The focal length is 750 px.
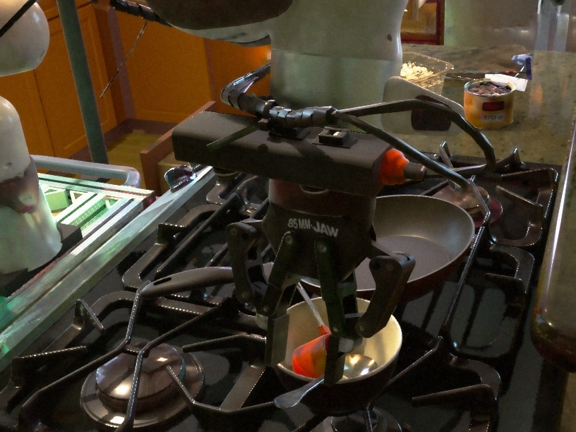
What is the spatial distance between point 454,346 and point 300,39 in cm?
39.6

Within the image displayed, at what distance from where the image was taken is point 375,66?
0.469m

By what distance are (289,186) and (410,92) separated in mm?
99

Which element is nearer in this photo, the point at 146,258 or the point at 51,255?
the point at 146,258

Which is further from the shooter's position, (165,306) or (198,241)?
(198,241)

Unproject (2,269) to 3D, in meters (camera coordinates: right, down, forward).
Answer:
(-0.405, 0.076, 1.064)

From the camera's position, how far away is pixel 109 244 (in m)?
1.108

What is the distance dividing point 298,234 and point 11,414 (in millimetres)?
411

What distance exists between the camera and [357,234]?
0.503m

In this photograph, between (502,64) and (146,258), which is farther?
(502,64)

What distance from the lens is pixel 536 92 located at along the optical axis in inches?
55.30

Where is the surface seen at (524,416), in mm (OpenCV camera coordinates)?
(219, 185, 697)

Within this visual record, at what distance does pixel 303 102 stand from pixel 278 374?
0.818ft

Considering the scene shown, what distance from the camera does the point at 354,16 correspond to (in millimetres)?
460

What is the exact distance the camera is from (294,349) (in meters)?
0.673

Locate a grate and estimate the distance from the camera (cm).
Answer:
(505,332), 76.0 cm

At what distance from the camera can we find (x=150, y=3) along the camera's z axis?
482 mm

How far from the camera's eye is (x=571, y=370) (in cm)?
54.7
